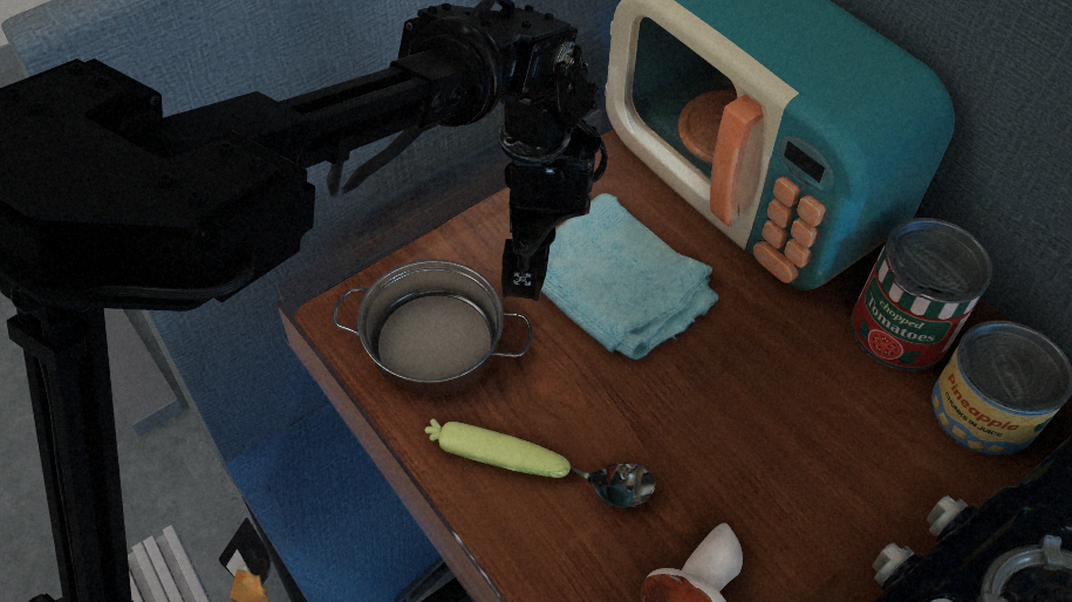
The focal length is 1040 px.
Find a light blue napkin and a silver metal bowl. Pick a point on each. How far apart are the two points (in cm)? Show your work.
Light blue napkin: pixel (663, 289), depth ≈ 74.2 cm
Silver metal bowl: pixel (457, 328), depth ≈ 73.7 cm
Difference in the image plane ≈ 14.9 cm
Depth difference = 74.2 − 73.7 = 0.5 cm
Total distance = √(difference in the image plane² + depth difference²) = √(14.9² + 0.5²) = 14.9 cm
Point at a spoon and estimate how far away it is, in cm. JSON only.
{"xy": [625, 483], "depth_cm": 65.6}
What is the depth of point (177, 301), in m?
0.306
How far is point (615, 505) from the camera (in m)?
0.642
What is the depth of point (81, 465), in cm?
35.7
